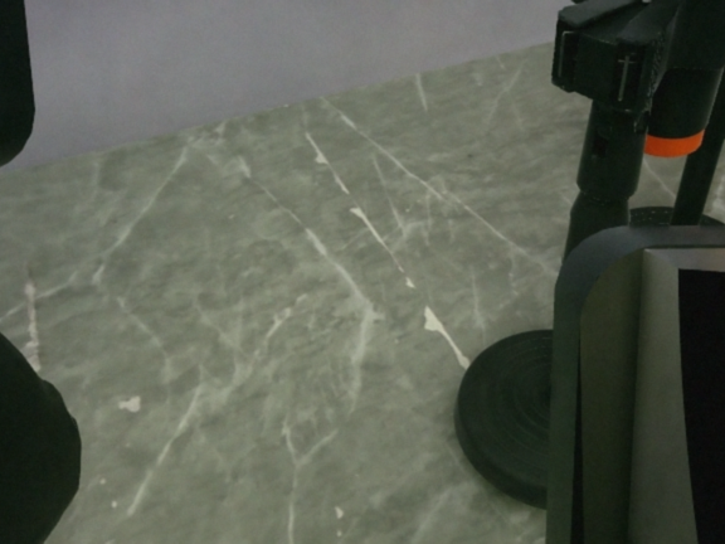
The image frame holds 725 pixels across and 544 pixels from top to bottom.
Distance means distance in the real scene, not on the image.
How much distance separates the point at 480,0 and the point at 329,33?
0.145 m

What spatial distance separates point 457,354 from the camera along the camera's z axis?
447mm

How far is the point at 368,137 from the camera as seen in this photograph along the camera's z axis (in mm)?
623

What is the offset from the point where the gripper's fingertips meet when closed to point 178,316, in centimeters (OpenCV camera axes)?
(-11.5, 0.9, 37.4)

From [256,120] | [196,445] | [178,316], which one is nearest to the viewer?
[196,445]

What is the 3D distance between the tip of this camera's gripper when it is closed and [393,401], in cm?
32.2

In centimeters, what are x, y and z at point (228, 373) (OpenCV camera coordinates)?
(-7.6, 5.8, 44.6)

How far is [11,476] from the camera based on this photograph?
3.65 inches

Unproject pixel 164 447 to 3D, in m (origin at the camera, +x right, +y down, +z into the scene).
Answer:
(-0.104, 0.092, 0.410)

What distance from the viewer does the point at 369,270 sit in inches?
19.88

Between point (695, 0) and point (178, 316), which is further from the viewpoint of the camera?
point (178, 316)

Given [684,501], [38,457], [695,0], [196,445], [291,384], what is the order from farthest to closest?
1. [291,384]
2. [196,445]
3. [695,0]
4. [38,457]
5. [684,501]

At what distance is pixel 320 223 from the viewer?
54.4cm

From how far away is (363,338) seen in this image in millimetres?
460

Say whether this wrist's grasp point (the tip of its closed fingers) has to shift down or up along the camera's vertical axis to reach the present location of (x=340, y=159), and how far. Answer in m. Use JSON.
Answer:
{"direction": "up", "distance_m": 0.106}

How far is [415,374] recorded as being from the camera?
17.22 inches

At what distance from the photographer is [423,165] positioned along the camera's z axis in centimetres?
59.1

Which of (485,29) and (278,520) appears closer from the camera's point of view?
(278,520)

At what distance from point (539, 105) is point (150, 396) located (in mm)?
402

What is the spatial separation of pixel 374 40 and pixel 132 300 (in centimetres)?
32.4

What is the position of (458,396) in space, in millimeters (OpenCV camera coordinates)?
(51, 66, 407)

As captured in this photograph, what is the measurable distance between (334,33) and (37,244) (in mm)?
294

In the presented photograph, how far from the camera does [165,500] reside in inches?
15.20

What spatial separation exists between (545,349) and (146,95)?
0.388 m

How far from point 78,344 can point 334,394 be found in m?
0.160

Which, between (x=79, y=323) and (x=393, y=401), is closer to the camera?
(x=393, y=401)

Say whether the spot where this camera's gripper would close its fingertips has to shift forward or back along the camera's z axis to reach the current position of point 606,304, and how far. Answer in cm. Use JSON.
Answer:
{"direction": "back", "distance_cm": 8.8}
